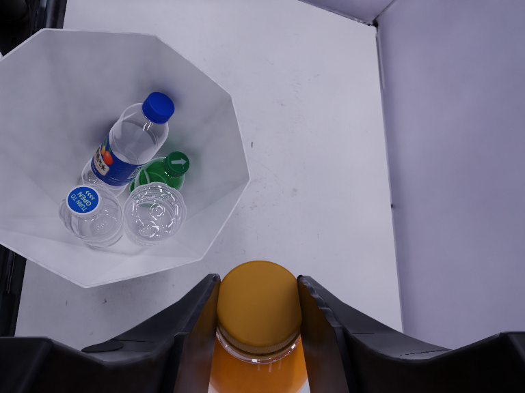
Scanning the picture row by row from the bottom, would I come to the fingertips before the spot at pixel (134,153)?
Yes.

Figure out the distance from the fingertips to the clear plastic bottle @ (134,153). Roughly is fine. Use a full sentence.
Measured at the fingertips, my distance to the clear plastic bottle @ (134,153) is 11 inches.

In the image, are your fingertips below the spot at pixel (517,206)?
Yes.

